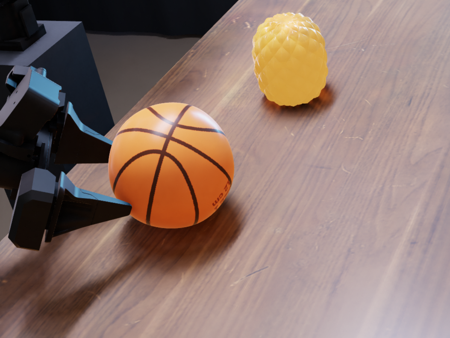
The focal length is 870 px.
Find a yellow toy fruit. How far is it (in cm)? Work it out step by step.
Pixel: (286, 79)
Edges: (284, 13), (295, 105)
Size in pixels = √((295 - 284)² + (105 - 13)²) = 93 px
True size ≈ 10.5 cm
Depth = focal length · true size / size in pixels = 870 · 10.5 / 93 = 98.2 cm
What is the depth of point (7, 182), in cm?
78.2
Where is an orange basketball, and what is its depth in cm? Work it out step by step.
Pixel: (181, 147)
Edges: (108, 165), (234, 165)
Size in pixels = 234 - 108 = 126 px
True size ≈ 11.5 cm
Depth = focal length · true size / size in pixels = 870 · 11.5 / 126 = 79.4 cm
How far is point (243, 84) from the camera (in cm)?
106.4
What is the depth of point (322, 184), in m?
0.860
